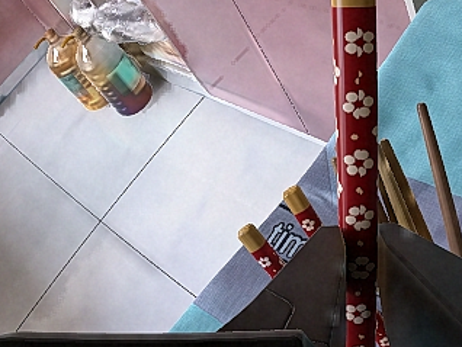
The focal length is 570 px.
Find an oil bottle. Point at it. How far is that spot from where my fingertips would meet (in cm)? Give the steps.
Where the fingertips would meet: at (352, 250), depth ≈ 11.4 cm
Oil bottle: at (131, 89), depth ≈ 175.0 cm
Forward = object depth − fingertip depth = 175.0 − 11.4 = 163.6 cm
Right of the fingertips ≈ -55.1 cm
Down from the fingertips ≈ -34.6 cm
Distance = √(forward² + right² + down²) = √(163.6² + (-55.1)² + (-34.6)²) = 176.1 cm
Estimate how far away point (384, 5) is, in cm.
78.8
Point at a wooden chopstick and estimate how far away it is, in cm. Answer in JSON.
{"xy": [363, 66], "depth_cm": 9.4}
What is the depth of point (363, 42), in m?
0.093
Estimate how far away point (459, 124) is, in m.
0.453
